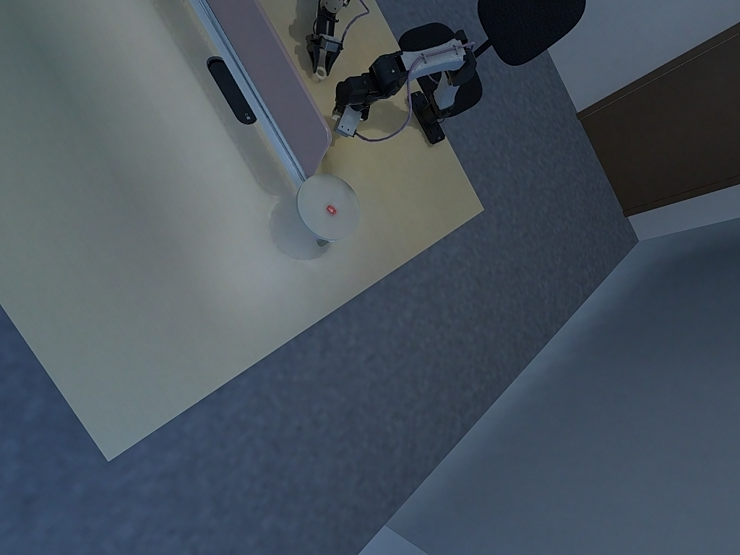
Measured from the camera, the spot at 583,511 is 1487 millimetres away.
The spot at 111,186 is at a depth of 980 millimetres.
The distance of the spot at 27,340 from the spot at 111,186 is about 387 millimetres.
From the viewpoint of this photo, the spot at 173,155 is 1063 millimetres away.
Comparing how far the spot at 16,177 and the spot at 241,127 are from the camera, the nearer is the spot at 16,177.
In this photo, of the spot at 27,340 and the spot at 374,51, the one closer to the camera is the spot at 27,340.
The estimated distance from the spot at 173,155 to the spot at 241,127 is 210 millimetres.
